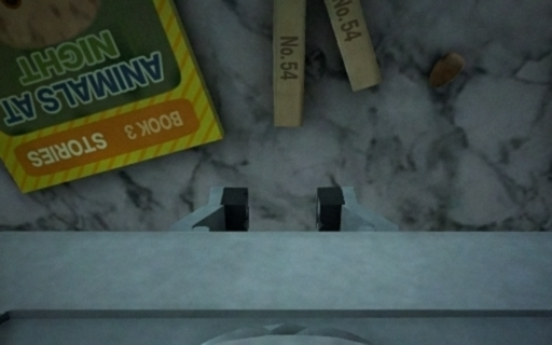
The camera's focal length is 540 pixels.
1. Compute the x-y correction (gripper frame, no approach) needed to point the gripper at the almond at (438, 80). Answer in centimetres. No need to be exact. Leave out the unit. Count right and down as positive.
+8, -2
2. How far is the almond at (438, 80) in front of your fingers, counting only the direction they point (centimetres)? No need to be exact. Leave out the unit.
9
3. My fingers vs point (465, 143): how far apart, left to right (centimetres)? No need to be exact. Leave out the unit. Count right as positive.
+11
4. hey which is nearer the gripper tips, point (142, 197) or the wooden block at (292, 105)?
wooden block at (292, 105)
5. point (475, 139) less than 6 cm from the end effector fingertips
Return a boolean.
false
6. How far forward is point (465, 143), measured from the fingertips along where the gripper points (centimetres)? No need to be exact. Leave out the unit.
10
